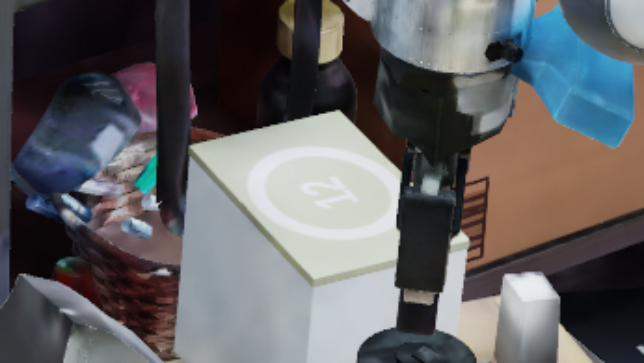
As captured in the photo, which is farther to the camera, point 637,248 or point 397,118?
point 637,248

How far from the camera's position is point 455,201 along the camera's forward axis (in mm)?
2371

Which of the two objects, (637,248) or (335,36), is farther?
(637,248)

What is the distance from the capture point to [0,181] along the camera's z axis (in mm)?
3061

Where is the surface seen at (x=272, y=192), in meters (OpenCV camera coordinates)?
(-0.030, 0.007, 2.738)

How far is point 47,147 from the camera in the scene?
10.642ft

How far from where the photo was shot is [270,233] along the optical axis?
2.70 metres

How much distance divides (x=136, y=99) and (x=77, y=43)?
32.8 centimetres

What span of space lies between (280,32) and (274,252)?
1.932ft

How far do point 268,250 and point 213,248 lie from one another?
7.7cm

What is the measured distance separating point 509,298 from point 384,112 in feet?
1.49

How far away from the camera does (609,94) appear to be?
234.7 cm

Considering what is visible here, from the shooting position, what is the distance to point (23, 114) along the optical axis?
3570 mm

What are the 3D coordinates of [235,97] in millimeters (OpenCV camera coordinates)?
(-70, -67, 3564)

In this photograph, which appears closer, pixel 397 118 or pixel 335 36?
pixel 397 118

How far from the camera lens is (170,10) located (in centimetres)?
306.1

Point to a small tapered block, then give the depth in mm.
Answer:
(523, 306), 2808 mm

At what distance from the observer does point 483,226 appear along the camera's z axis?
338.9cm
